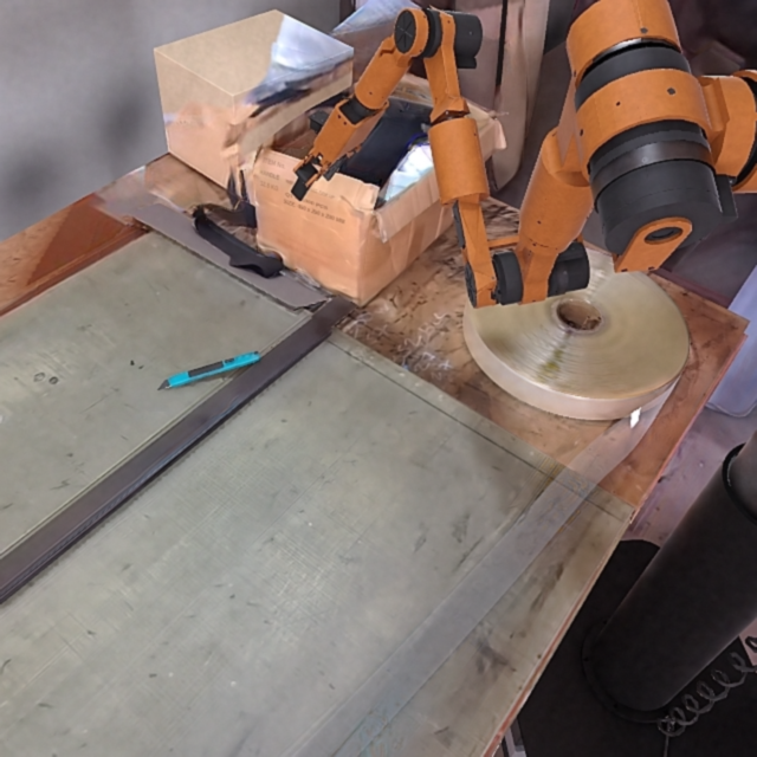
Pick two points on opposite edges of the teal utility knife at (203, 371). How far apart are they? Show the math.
Physical size ~ 16.3 cm
Edge pixels: (159, 385), (258, 355)
Size in the image = sqrt((258 - 159)**2 + (385 - 355)**2) = 103 px
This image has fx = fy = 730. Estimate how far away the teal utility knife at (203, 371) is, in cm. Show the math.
Distance = focal length * physical size / size in the image = 730 * 16.3 / 103 = 115.5 cm
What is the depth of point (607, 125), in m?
0.474
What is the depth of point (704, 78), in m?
0.494
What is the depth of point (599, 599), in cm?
142.8
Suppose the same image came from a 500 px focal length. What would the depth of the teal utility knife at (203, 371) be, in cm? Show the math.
Distance = focal length * physical size / size in the image = 500 * 16.3 / 103 = 79.1 cm
